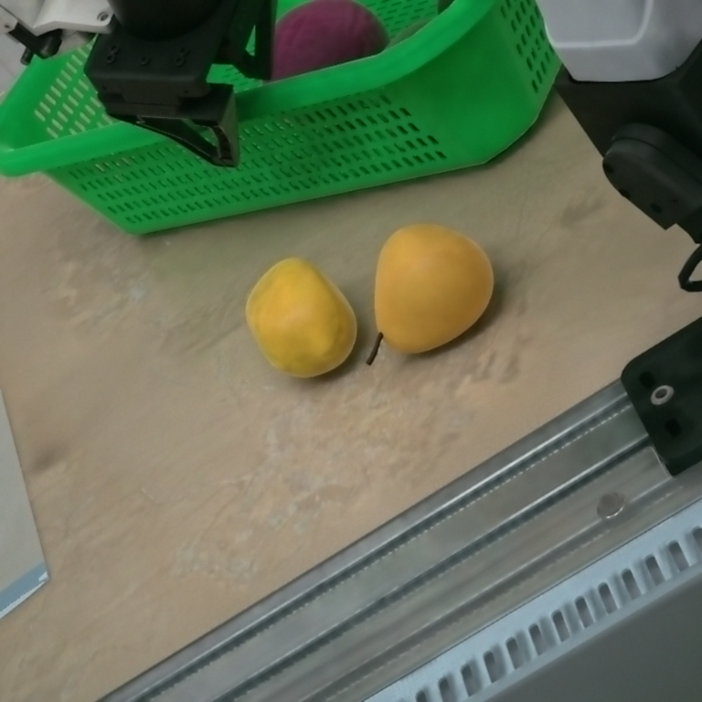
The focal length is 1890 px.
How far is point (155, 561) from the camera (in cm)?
90.6
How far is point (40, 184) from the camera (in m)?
1.286
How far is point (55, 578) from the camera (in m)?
0.945
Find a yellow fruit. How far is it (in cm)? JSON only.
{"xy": [412, 270], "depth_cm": 86.0}
